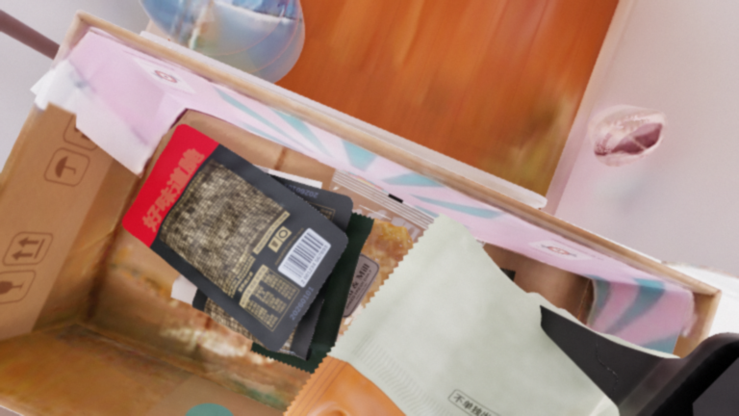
> Can you tell how far the spot at (370, 374) is from the camera?
[1] 0.26 m
[2] 0.17 m
[3] 0.11 m
2
> Which one's further back, the spot at (253, 36) or the spot at (176, 324)?
[1] the spot at (253, 36)
[2] the spot at (176, 324)
1
> How far does the camera sit from the spot at (213, 273)?
[1] 0.09 m
[2] 0.25 m
[3] 0.15 m
2
> The spot at (447, 253) — depth?
[1] 0.56 m
[2] 0.15 m
[3] 0.29 m
[4] 0.08 m
2
